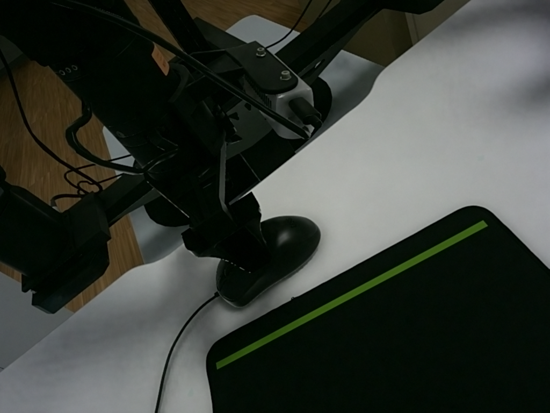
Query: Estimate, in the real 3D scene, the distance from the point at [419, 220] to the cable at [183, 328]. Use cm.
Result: 24.2 centimetres.
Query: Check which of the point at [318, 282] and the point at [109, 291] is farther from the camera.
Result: The point at [109, 291].
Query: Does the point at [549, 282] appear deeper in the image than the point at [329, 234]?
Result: No.
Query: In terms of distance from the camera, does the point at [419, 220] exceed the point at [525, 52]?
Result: No.
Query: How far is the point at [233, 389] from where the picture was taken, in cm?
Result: 33.6 centimetres.
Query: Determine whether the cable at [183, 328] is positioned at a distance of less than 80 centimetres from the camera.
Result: Yes.
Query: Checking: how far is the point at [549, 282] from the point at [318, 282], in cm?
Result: 17.5 centimetres.
